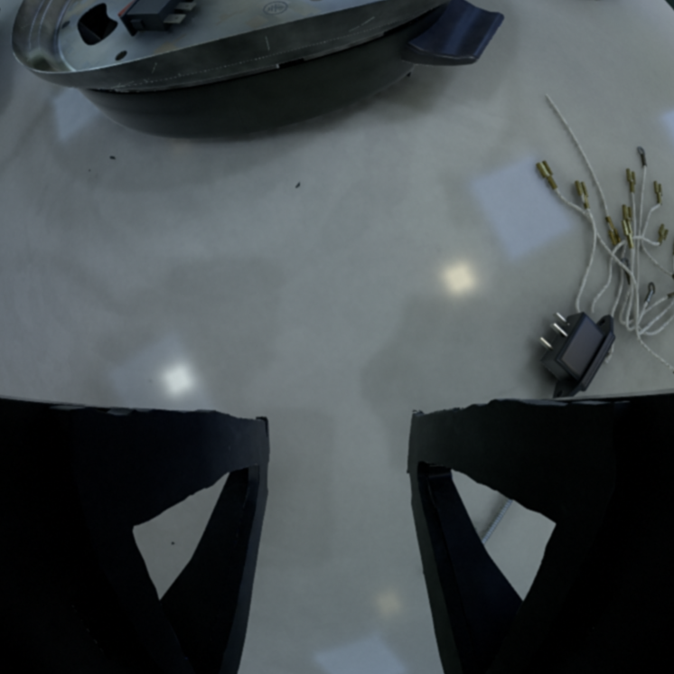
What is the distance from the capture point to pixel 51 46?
0.316 feet

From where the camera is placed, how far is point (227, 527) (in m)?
0.060

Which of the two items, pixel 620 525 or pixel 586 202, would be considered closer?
pixel 620 525

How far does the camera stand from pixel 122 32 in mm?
98

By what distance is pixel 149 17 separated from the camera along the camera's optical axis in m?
0.087

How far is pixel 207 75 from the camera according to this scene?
0.305 ft

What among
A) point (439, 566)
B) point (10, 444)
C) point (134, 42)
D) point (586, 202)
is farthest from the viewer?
point (586, 202)

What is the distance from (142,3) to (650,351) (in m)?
0.276

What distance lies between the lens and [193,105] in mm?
110

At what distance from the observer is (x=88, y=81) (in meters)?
0.078

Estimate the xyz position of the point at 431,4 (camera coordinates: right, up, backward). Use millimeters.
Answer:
(31, 109, -79)

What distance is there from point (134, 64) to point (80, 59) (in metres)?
0.078

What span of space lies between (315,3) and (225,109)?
5.8 centimetres

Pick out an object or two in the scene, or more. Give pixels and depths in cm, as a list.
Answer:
- white wire (581,190): 14.0 cm
- round housing (326,86): 11.6 cm

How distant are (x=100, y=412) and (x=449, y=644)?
6.0 centimetres

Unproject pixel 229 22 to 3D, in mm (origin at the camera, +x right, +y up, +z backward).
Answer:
(-41, 123, -98)

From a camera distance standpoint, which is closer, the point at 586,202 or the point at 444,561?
the point at 444,561

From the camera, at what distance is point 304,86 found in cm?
11.2
